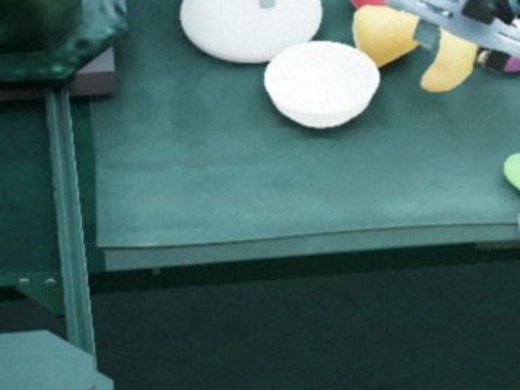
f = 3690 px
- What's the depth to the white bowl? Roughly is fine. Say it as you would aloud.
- eleven feet
